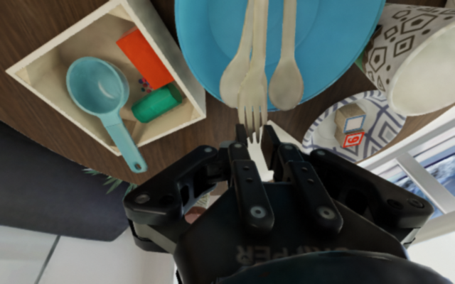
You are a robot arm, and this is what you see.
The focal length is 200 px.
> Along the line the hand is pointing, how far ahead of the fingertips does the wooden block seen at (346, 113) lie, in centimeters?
13.3cm
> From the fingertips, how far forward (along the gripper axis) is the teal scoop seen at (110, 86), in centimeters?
10.2cm
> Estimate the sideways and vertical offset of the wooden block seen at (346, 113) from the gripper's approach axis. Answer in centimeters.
right 16.1cm, down 3.2cm
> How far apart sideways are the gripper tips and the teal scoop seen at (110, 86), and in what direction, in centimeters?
left 16.2cm
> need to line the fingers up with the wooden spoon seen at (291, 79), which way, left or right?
right
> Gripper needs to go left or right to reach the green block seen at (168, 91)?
left
